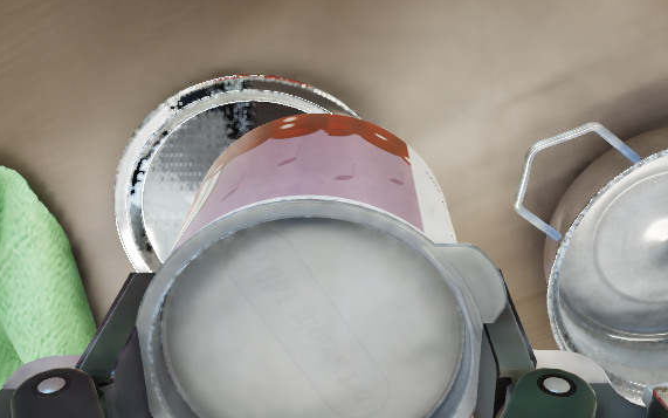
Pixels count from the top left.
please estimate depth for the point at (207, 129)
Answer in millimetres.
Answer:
239 millimetres
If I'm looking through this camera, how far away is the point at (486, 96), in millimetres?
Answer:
235 millimetres
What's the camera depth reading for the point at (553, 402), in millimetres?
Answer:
107 millimetres
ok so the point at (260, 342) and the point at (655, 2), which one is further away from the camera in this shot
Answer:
the point at (655, 2)
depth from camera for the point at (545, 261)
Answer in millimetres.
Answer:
251 millimetres
